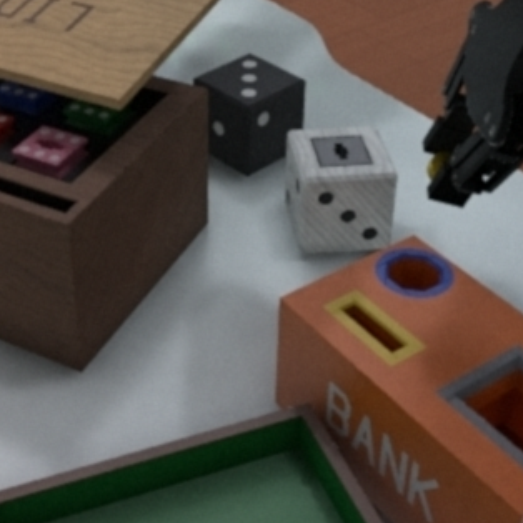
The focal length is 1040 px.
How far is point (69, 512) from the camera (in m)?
0.40
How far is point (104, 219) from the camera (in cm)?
45.5
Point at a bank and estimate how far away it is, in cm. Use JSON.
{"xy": [518, 413], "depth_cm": 42.5}
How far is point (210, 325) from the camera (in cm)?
49.8
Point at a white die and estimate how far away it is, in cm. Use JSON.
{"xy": [368, 190], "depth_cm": 52.0}
